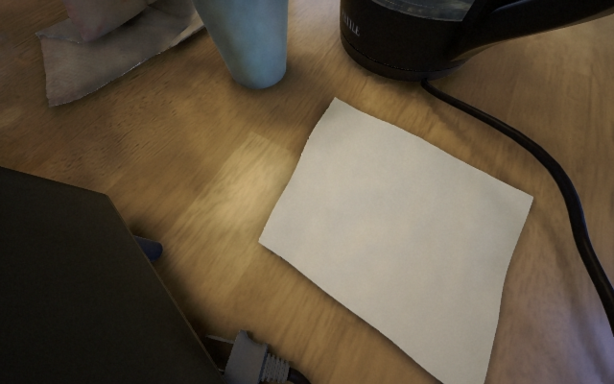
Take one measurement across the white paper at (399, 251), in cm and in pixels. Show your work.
Real size: about 13.6 cm
Edge pixels: (364, 320), (450, 155)
Apparent size = sqrt((450 - 364)^2 + (320 - 155)^2) = 186 px
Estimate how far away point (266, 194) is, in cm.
14.8
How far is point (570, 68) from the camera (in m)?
0.198
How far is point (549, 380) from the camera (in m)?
0.108
